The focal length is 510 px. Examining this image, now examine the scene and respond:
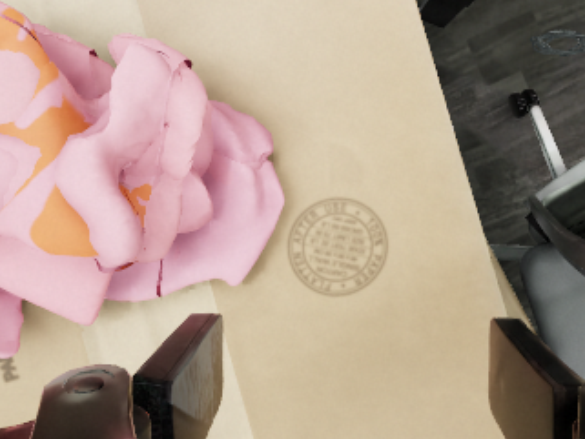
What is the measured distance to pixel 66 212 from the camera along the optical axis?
202 mm

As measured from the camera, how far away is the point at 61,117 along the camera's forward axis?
205 millimetres

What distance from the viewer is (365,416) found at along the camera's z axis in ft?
0.93

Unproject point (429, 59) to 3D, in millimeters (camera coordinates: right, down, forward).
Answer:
(73, -84, 250)

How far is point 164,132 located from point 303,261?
0.332 ft

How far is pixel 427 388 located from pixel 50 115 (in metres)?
0.22

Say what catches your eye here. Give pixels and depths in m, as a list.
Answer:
- pink shirt [41, 219]: 0.201 m

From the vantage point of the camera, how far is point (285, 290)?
27.6 centimetres

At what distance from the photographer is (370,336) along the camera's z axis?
0.909 ft

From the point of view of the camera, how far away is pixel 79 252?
8.26 inches

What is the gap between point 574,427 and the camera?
77 millimetres

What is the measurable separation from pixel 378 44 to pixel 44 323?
22.6 cm

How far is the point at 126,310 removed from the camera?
0.932 feet

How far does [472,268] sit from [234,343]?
0.13m

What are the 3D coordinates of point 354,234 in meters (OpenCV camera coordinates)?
(0.035, 0.006, 0.268)
